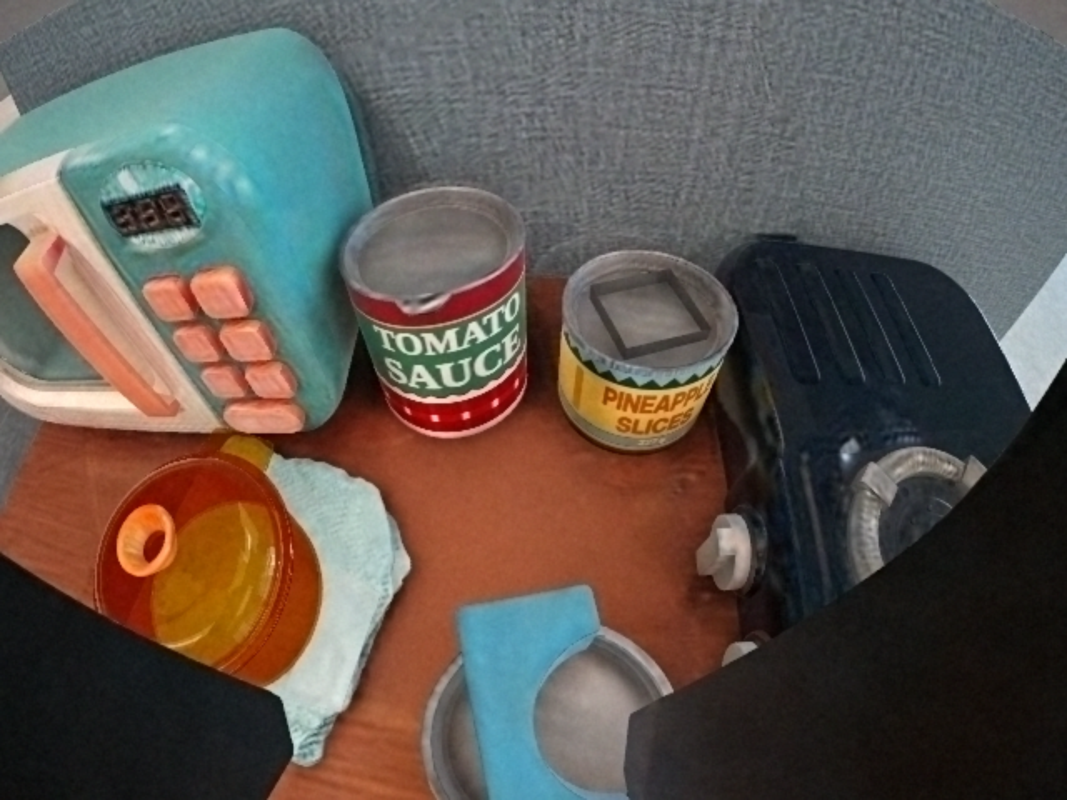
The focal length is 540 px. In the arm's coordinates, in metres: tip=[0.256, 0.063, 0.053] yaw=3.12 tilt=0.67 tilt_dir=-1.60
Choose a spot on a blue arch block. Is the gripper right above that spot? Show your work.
Blue arch block: pixel (549, 625)
Going straight down, the gripper lands at: (488, 733)
Error right in the image: about 0.015 m
Error up in the image: about 0.024 m
Image right, in the arm's axes = (cos(yaw), sin(yaw)) = (cos(3.12), sin(3.12)) = (-1.000, 0.022)
Image up, in the arm's axes = (-sin(yaw), cos(yaw)) = (-0.022, -1.000)
Move = error right * image right + error up * image up = 0.015 * (-1.000, 0.022) + 0.024 * (-0.022, -1.000) = (-0.016, -0.024) m
Goal = tip + move = (0.256, 0.063) + (-0.016, -0.024) = (0.240, 0.039) m
Distance to move = sqrt((-0.016)^2 + (-0.024)^2) = 0.029 m
Lined up (within 0.02 m)? 0.029 >= 0.02, so no
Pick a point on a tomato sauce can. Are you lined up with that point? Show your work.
Tomato sauce can: pixel (449, 392)
Going straight down, the gripper lands at: (488, 733)
Error right in the image: about -0.021 m
Error up in the image: about 0.122 m
Image right, in the arm's axes = (cos(yaw), sin(yaw)) = (cos(3.12), sin(3.12)) = (-1.000, 0.022)
Image up, in the arm's axes = (-sin(yaw), cos(yaw)) = (-0.022, -1.000)
Move = error right * image right + error up * image up = -0.021 * (-1.000, 0.022) + 0.122 * (-0.022, -1.000) = (0.018, -0.122) m
Goal = tip + move = (0.256, 0.063) + (0.018, -0.122) = (0.274, -0.059) m
Distance to move = sqrt(0.018^2 + (-0.122)^2) = 0.123 m
Lined up (within 0.02 m)? 0.123 >= 0.02, so no
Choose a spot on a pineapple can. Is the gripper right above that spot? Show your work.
Pineapple can: pixel (626, 415)
Going straight down, the gripper lands at: (488, 733)
Error right in the image: about 0.048 m
Error up in the image: about 0.114 m
Image right, in the arm's axes = (cos(yaw), sin(yaw)) = (cos(3.12), sin(3.12)) = (-1.000, 0.022)
Image up, in the arm's axes = (-sin(yaw), cos(yaw)) = (-0.022, -1.000)
Move = error right * image right + error up * image up = 0.048 * (-1.000, 0.022) + 0.114 * (-0.022, -1.000) = (-0.051, -0.113) m
Goal = tip + move = (0.256, 0.063) + (-0.051, -0.113) = (0.205, -0.050) m
Distance to move = sqrt((-0.051)^2 + (-0.113)^2) = 0.124 m
Lined up (within 0.02 m)? 0.124 >= 0.02, so no
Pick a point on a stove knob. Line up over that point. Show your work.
Stove knob: pixel (727, 549)
Going straight down, the gripper lands at: (488, 733)
Error right in the image: about 0.079 m
Error up in the image: about 0.059 m
Image right, in the arm's axes = (cos(yaw), sin(yaw)) = (cos(3.12), sin(3.12)) = (-1.000, 0.022)
Image up, in the arm's axes = (-sin(yaw), cos(yaw)) = (-0.022, -1.000)
Move = error right * image right + error up * image up = 0.079 * (-1.000, 0.022) + 0.059 * (-0.022, -1.000) = (-0.080, -0.057) m
Goal = tip + move = (0.256, 0.063) + (-0.080, -0.057) = (0.176, 0.006) m
Distance to move = sqrt((-0.080)^2 + (-0.057)^2) = 0.098 m
Lined up before moving (within 0.02 m)? 0.098 >= 0.02, so no
